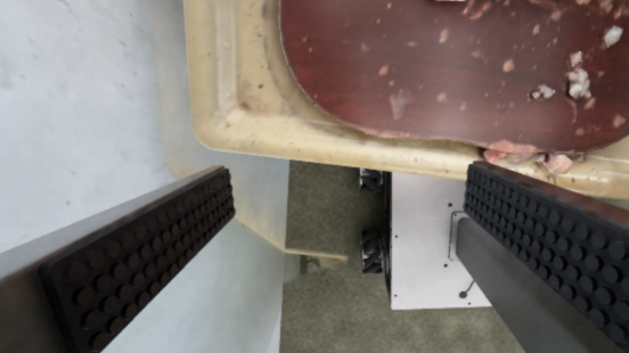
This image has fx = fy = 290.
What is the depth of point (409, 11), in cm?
21.9
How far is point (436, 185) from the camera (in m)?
0.877
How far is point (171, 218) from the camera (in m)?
0.074
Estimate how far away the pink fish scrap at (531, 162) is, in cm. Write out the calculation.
Actual size ≈ 7.9 cm
Edges: (485, 159), (571, 165)
Apparent size = √((571 - 485)² + (165 - 159)²) = 86 px
Depth = focal length × actual size / apparent size = 290 × 7.9 / 86 = 26.6 cm
